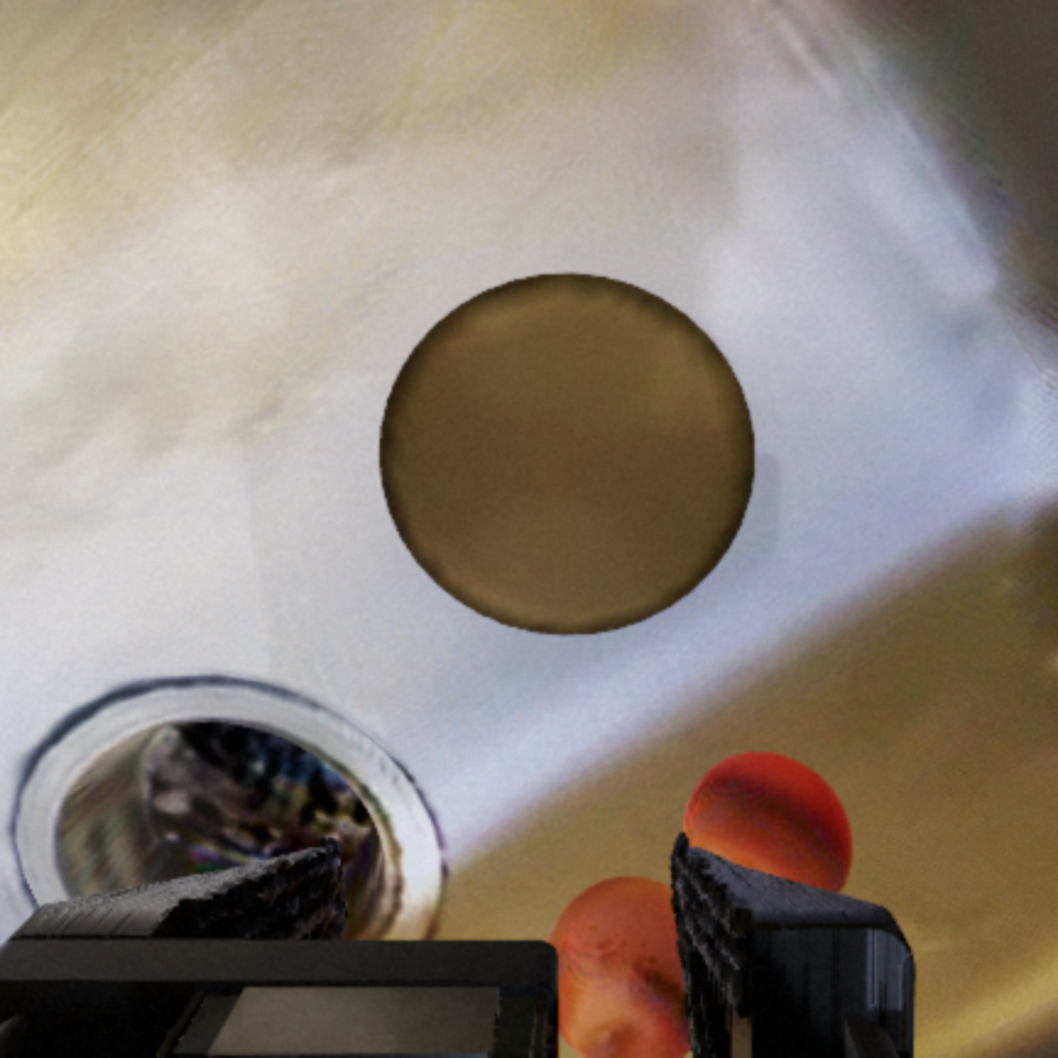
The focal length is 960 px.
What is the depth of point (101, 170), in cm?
19.0
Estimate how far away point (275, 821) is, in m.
0.29
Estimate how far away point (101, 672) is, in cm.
24.0
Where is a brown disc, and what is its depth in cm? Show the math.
Location: (603, 429)
Endpoints: (379, 454), (754, 454)
Apparent size = 754 - 379 = 375 px
Actual size ~ 8.0 cm
Depth = focal length * actual size / apparent size = 960 * 8.0 / 375 = 20.5 cm
